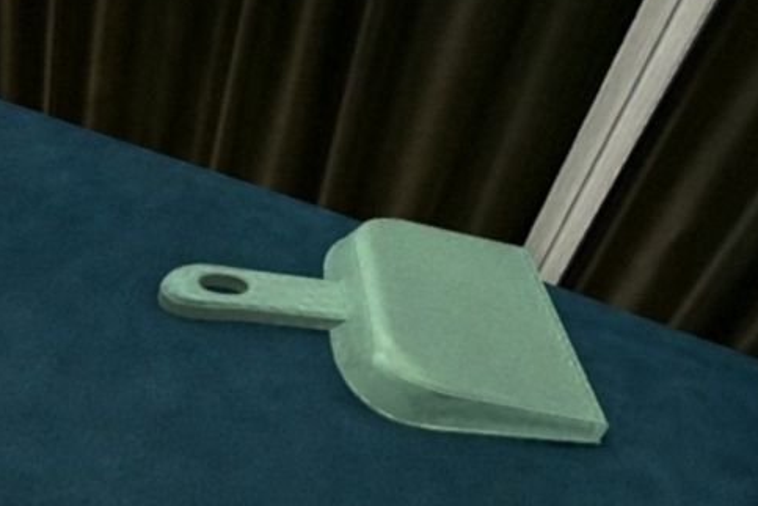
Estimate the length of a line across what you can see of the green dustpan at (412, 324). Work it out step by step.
Physical size ≈ 20.5 cm
Opposite edges: (172, 270), (580, 363)
Size in the image = √((580 − 172)² + (363 − 270)²) = 418 px
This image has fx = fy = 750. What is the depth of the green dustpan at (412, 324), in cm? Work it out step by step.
Depth = focal length × physical size / size in the image = 750 × 20.5 / 418 = 36.8 cm
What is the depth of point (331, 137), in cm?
58.5
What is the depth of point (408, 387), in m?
0.32
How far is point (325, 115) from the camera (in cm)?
57.5
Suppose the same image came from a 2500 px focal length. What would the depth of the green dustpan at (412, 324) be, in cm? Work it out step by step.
Depth = focal length × physical size / size in the image = 2500 × 20.5 / 418 = 122.6 cm
